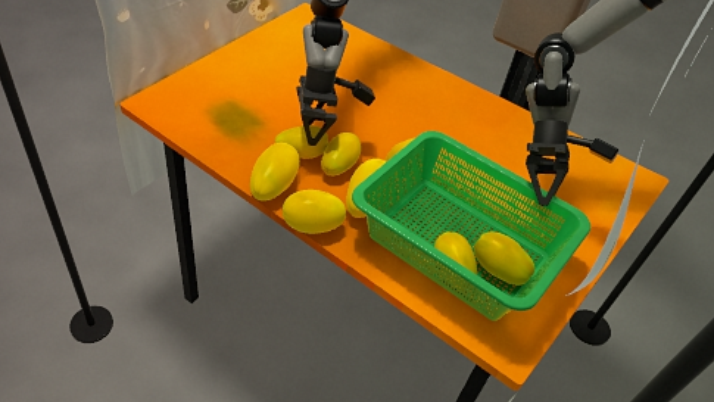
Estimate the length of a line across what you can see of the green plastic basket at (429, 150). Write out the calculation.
Physical size ≈ 34.0 cm
Edge pixels: (385, 162), (554, 278)
Apparent size = √((554 − 385)² + (278 − 162)²) = 205 px
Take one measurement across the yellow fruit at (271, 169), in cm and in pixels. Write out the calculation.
Physical size ≈ 7.7 cm
Edge pixels: (259, 157), (288, 186)
Apparent size = √((288 − 259)² + (186 − 157)²) = 41 px
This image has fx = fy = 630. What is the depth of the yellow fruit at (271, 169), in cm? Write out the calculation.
Depth = focal length × physical size ÷ apparent size = 630 × 7.7 ÷ 41 = 118.3 cm
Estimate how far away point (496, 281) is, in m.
1.08
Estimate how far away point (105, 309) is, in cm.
183.6
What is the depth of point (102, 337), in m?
1.78
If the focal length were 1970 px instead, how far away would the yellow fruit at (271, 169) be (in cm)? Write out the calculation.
Depth = focal length × physical size ÷ apparent size = 1970 × 7.7 ÷ 41 = 370.0 cm
